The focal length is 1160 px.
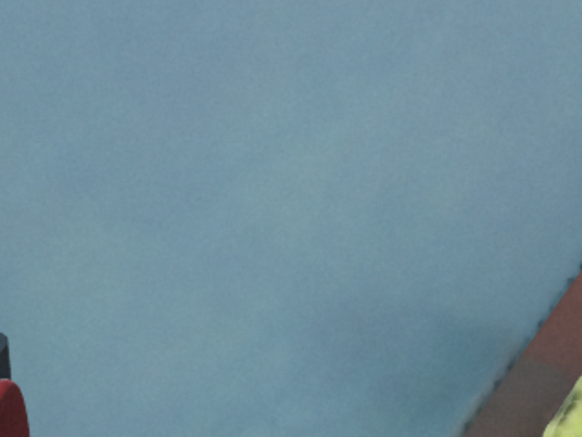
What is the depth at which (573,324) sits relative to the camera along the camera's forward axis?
0.370m

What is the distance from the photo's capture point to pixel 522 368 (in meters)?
0.360

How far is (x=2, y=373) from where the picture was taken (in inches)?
5.71

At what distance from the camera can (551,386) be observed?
0.350 m
